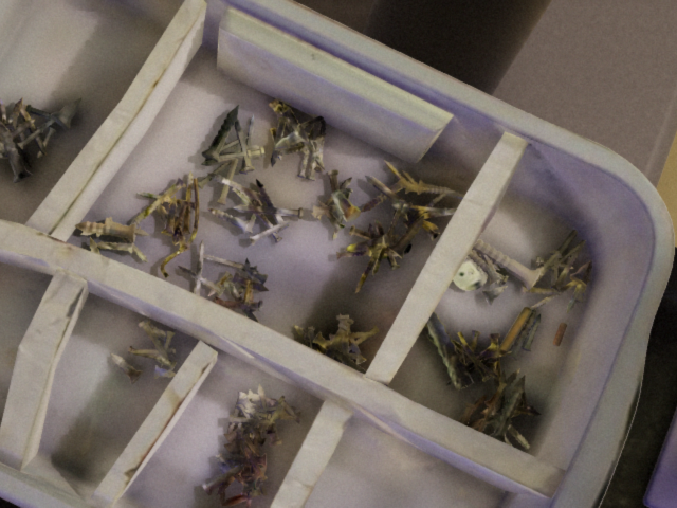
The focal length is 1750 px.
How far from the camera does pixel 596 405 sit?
815 millimetres

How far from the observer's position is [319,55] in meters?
0.845

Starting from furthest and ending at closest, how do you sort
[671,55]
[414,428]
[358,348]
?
1. [671,55]
2. [358,348]
3. [414,428]

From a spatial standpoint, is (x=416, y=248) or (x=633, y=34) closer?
(x=416, y=248)

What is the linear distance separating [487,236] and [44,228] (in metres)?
0.222

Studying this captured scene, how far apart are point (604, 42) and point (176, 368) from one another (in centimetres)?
86.5

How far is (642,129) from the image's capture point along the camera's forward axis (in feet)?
5.267

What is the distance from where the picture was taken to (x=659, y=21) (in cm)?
162.9

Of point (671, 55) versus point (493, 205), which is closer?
point (493, 205)

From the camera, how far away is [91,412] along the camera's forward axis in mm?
851

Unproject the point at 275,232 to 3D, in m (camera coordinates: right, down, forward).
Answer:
(-0.031, -0.011, 0.871)

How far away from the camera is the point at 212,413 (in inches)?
33.70

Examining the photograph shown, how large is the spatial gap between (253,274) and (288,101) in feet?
0.298

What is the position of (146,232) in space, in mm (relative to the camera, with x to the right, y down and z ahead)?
(-96, -11, 870)

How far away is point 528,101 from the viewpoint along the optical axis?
1.600 meters

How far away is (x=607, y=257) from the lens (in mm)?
870

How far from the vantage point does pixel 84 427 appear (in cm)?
85.0

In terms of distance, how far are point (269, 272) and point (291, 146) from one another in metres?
0.066

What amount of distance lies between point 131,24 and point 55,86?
0.050 metres

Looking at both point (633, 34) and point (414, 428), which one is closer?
point (414, 428)

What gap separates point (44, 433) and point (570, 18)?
2.967 ft

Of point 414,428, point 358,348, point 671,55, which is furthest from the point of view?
point 671,55

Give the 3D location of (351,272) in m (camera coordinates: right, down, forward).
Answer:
(0.007, 0.009, 0.874)
